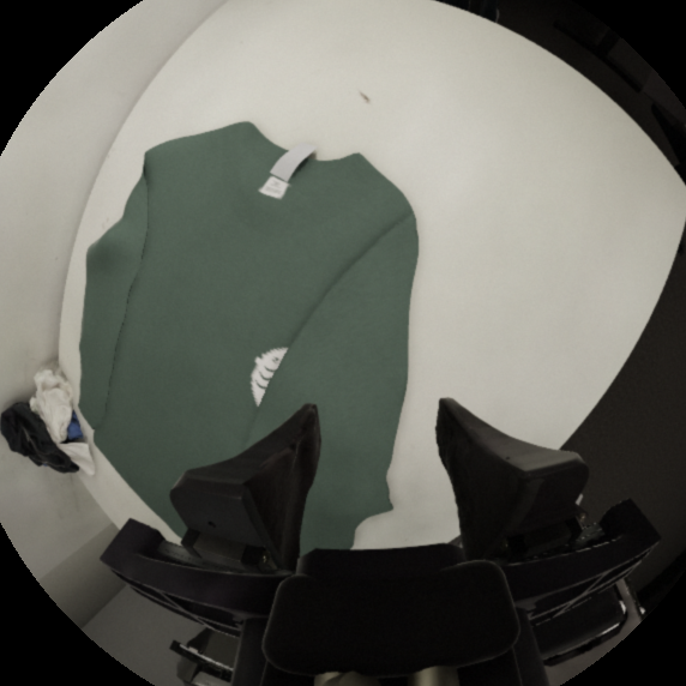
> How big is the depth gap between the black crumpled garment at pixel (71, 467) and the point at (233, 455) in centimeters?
15.9
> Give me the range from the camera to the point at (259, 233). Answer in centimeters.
23.5
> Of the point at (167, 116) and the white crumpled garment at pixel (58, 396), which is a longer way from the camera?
white crumpled garment at pixel (58, 396)
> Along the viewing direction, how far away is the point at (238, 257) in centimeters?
24.5
